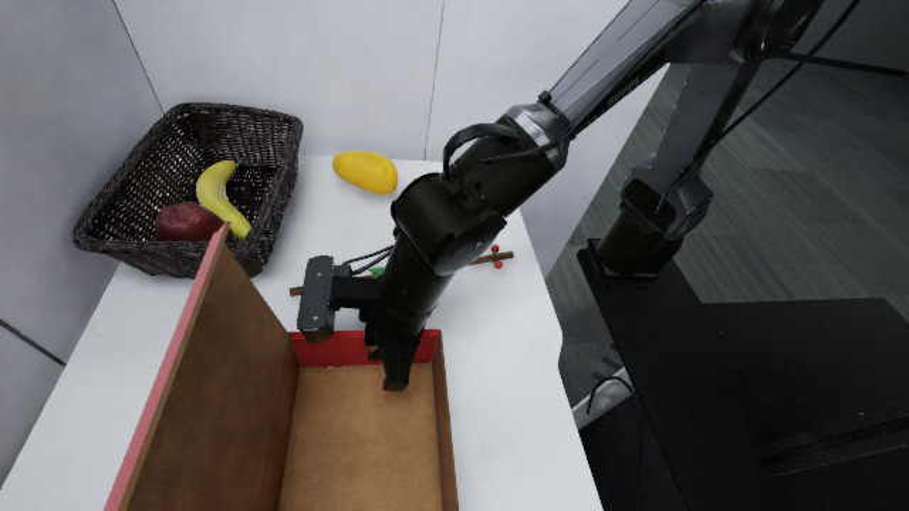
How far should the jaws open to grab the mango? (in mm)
The mango: about 64 mm.
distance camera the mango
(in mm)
Roughly 618 mm.
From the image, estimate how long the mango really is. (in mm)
That's around 118 mm.
